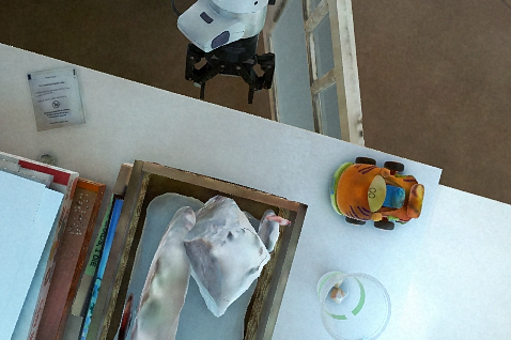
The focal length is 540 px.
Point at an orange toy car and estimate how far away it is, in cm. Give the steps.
Position in the image: (362, 190)
Opposite edges: (330, 185), (423, 201)
Size in pixels = sqrt((423 - 330)^2 + (201 - 185)^2) = 94 px
Actual size ≈ 12.8 cm
Distance from the camera = focal length * actual size / size in pixels = 540 * 12.8 / 94 = 73.5 cm
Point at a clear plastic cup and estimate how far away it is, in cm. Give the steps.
Position in the image: (360, 310)
Opposite edges: (320, 308), (391, 308)
Size in pixels = 391 - 320 = 71 px
Actual size ≈ 9.0 cm
Distance from the camera = focal length * actual size / size in pixels = 540 * 9.0 / 71 = 68.5 cm
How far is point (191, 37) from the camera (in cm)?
74.9
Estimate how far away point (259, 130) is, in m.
0.771
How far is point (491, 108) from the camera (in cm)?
195.9
